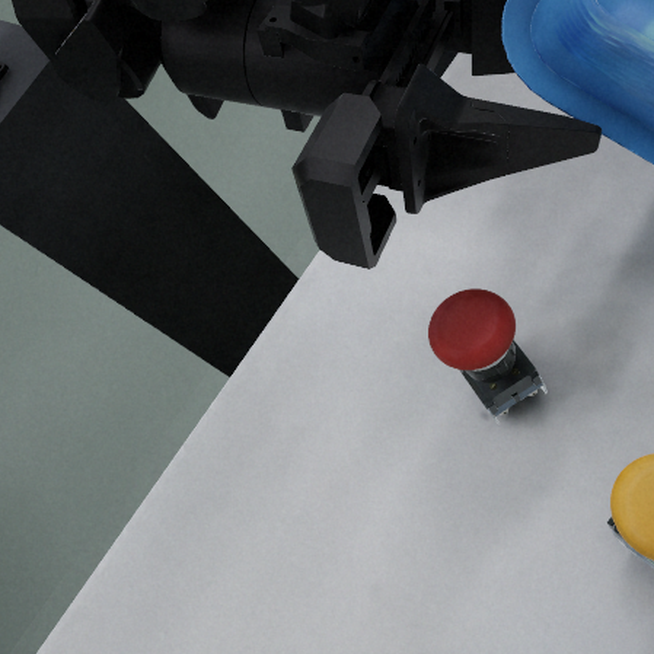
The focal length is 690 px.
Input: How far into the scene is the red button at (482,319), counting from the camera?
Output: The camera sees the red button at (482,319) at a depth of 305 mm.
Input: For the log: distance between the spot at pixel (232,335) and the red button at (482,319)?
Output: The actual distance between the spot at pixel (232,335) and the red button at (482,319) is close to 497 mm.
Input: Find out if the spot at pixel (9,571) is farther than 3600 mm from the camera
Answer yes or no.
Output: no
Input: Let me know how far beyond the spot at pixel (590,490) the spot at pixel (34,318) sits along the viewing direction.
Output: The spot at pixel (34,318) is farther from the camera than the spot at pixel (590,490) by 1456 mm.
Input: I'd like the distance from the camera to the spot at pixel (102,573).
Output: From where the picture was taken, the spot at pixel (102,573) is about 432 mm away.
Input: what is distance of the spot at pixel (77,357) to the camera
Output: Measured from the camera, the spot at pixel (77,357) is 1659 mm away.
